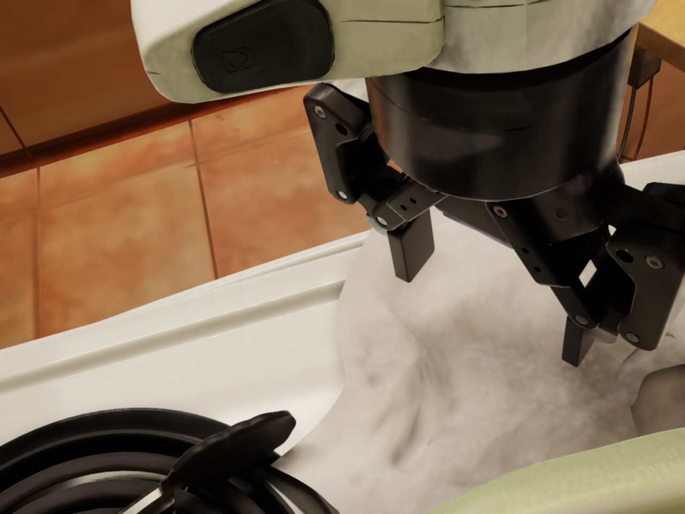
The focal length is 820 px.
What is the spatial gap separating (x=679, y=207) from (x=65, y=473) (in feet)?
0.934

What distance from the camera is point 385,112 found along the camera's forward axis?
0.223 metres

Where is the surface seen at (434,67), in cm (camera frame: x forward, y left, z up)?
(18.3, -2.0, 4.2)

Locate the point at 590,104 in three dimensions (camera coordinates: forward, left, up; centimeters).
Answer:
(20.6, -6.2, 3.8)

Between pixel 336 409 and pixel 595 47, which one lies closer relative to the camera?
pixel 595 47

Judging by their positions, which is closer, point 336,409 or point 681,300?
point 681,300

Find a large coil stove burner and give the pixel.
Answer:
(46, 476)

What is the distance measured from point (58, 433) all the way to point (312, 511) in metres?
0.131

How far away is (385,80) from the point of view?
0.210m

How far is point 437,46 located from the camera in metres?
0.175

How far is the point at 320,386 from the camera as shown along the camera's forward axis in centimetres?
38.5

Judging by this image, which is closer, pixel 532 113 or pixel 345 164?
pixel 532 113

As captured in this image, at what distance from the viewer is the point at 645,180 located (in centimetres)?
40.9

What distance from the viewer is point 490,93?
0.637 ft

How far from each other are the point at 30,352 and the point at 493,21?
32.8 cm

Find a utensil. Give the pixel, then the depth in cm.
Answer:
[198, 460], 33.5 cm

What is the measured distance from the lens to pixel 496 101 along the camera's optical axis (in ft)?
0.643

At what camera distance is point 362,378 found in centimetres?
37.1

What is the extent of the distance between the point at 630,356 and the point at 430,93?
19.6 centimetres
